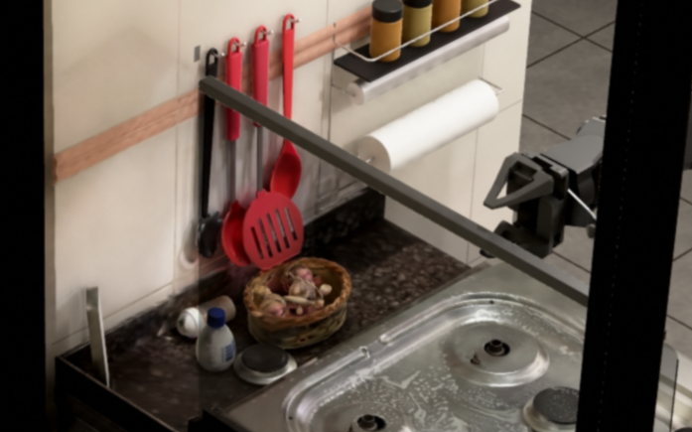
distance from camera to the paper towel roll located at x=465, y=117?
The camera sees the paper towel roll located at x=465, y=117 at a depth of 15.3 ft.
Estimate, in the real 3D scene, the distance from the paper towel roll located at x=465, y=117 to the grey slab located at x=93, y=316.
The direct distance between the paper towel roll located at x=465, y=117 and the grey slab located at x=93, y=316 works out to 2.2 ft.
What depth does the camera see the spice shaker located at x=388, y=20 at?
The spice shaker located at x=388, y=20 lies at roughly 14.7 ft from the camera.
Checking: how far is the grey slab located at x=93, y=316 from my camera right now?
The distance from the camera to the grey slab located at x=93, y=316 comes out to 14.0 ft.
The red slotted spatula located at x=259, y=60 and the spot at pixel x=507, y=150: distance?
The actual distance between the red slotted spatula located at x=259, y=60 and the spot at pixel x=507, y=150 is close to 2.2 ft.
Need depth of the spot at pixel x=11, y=180 from the camera.
From where the picture was taken, the spot at pixel x=11, y=180 is about 13.9 ft away.
